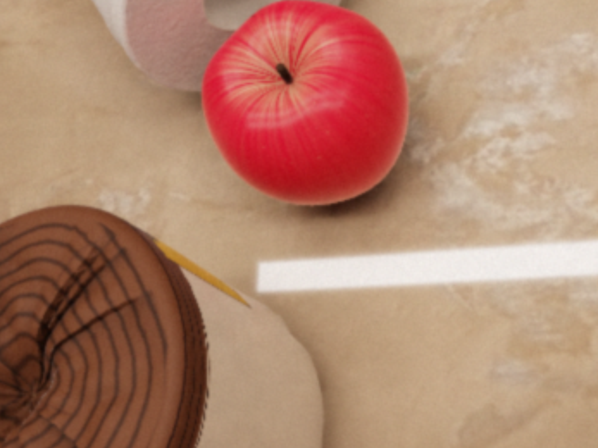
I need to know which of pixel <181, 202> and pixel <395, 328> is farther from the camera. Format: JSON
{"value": "pixel <181, 202>"}

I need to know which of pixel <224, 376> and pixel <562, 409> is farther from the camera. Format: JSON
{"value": "pixel <562, 409>"}

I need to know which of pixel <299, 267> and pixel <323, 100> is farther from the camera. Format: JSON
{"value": "pixel <299, 267>"}

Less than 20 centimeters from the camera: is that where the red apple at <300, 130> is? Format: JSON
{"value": false}

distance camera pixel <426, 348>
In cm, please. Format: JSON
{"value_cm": 30.1}

